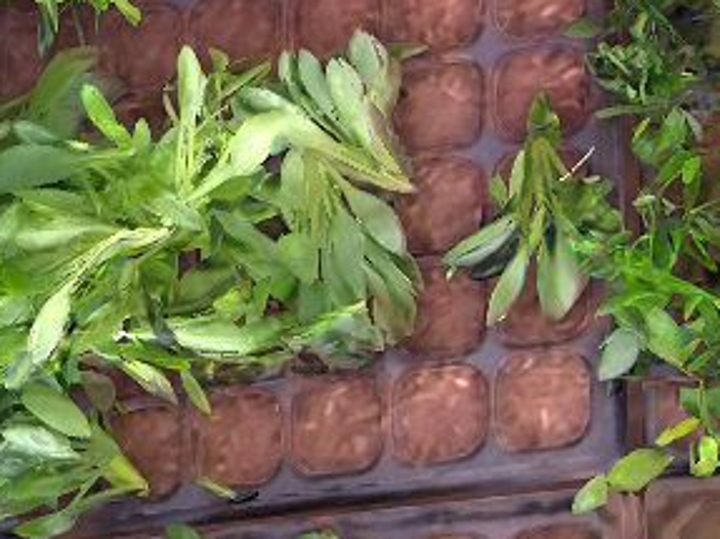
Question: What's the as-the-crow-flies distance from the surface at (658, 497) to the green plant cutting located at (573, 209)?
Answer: 0.12 meters.

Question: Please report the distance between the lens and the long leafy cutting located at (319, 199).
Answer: 1.68 meters.

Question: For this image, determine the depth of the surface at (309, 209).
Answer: 1.67 meters.

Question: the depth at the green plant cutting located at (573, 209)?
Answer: 1.66 meters.

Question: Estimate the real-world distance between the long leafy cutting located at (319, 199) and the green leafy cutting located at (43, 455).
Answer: 0.15 meters.

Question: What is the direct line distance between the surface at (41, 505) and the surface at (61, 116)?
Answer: 0.16 meters.

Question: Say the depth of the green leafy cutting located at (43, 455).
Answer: 1.67 meters.

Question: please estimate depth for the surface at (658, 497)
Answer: 1.62 meters.

